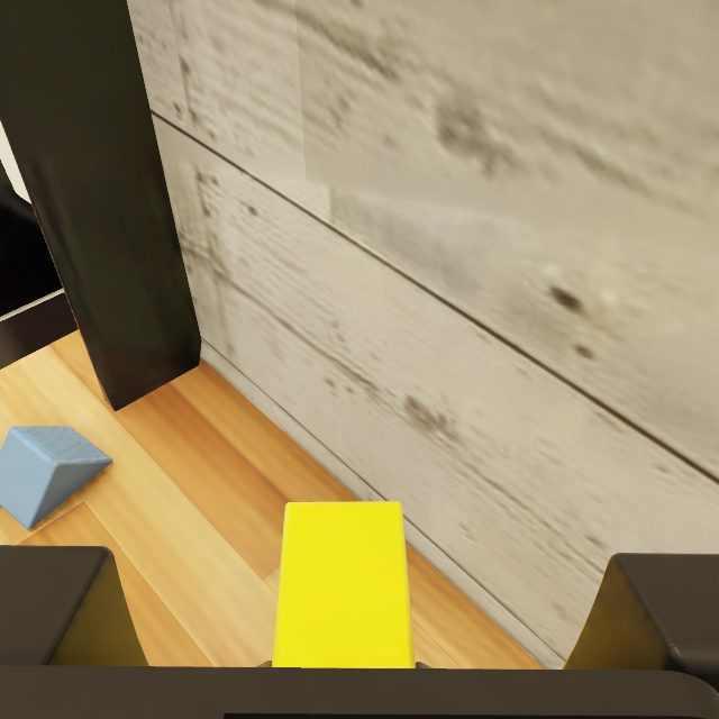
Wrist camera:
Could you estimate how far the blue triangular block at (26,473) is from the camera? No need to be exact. Around 27 centimeters.
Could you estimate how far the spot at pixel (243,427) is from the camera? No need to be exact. Around 30 centimeters.
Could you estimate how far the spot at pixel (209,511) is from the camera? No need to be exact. Around 27 centimeters.
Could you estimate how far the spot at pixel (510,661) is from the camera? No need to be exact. Around 23 centimeters.
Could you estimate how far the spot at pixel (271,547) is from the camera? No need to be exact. Around 26 centimeters.
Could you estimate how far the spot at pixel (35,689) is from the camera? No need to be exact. Around 4 centimeters.
